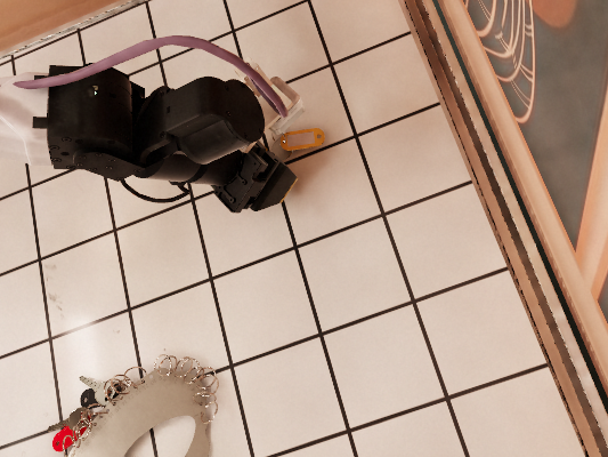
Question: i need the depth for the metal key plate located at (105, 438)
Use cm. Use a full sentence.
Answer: The range from the camera to the metal key plate located at (105, 438) is 76 cm.

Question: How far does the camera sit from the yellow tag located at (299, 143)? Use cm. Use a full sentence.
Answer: The range from the camera to the yellow tag located at (299, 143) is 82 cm.

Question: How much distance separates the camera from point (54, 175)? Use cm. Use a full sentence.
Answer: The depth of point (54, 175) is 91 cm.

